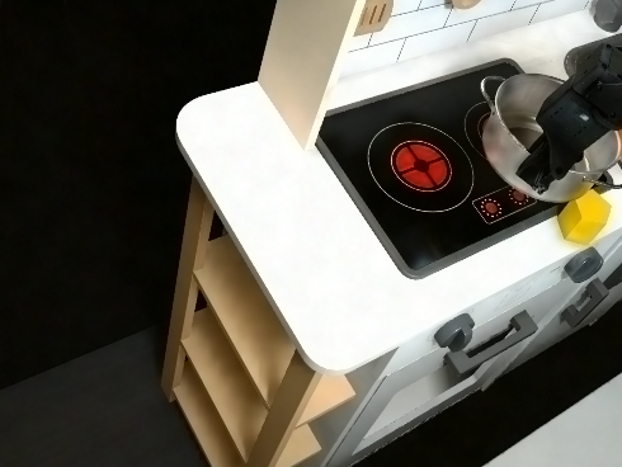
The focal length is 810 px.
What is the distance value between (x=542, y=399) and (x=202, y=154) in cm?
80.8

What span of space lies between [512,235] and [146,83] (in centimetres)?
91.1

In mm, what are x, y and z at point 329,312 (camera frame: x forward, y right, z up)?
(678, 17, -64)

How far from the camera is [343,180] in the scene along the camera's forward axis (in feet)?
2.458

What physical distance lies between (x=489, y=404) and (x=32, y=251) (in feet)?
2.384

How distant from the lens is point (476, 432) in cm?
125.1

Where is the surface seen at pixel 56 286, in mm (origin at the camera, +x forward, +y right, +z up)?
(1249, -360, -73)

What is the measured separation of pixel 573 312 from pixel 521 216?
349 millimetres

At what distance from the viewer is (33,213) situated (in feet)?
4.281

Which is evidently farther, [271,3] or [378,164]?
[271,3]

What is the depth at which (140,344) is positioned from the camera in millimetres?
1231

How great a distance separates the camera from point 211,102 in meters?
0.773

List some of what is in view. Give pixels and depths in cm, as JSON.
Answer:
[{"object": "yellow block", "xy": [580, 215], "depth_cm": 73.7}]

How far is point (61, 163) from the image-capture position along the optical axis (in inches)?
53.62

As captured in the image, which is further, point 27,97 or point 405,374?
point 27,97

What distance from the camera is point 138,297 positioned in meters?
1.263

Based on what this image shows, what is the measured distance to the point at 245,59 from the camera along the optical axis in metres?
1.563
